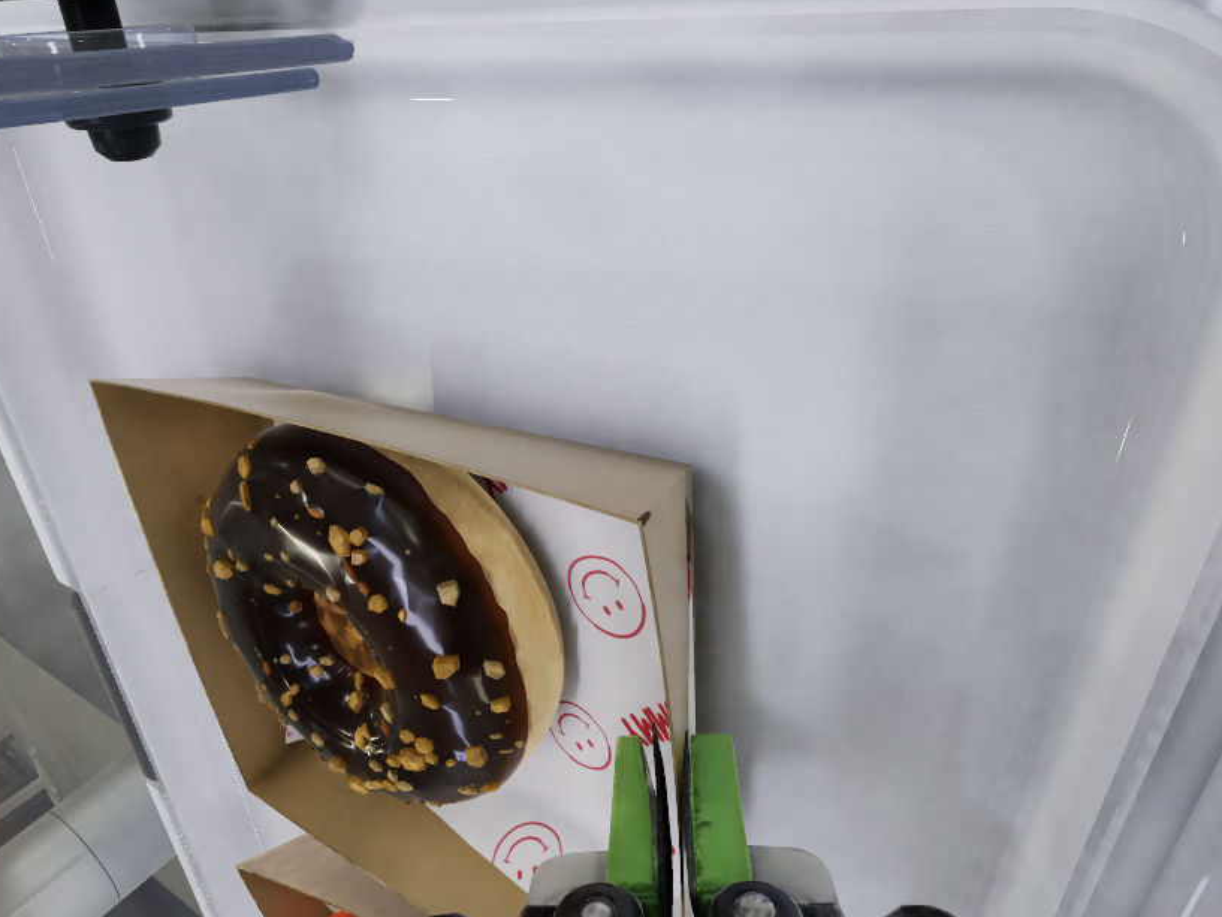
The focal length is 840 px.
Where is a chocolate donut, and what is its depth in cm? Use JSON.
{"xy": [430, 638], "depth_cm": 15.6}
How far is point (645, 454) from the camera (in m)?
0.151
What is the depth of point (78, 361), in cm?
25.2
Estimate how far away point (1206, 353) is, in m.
0.092
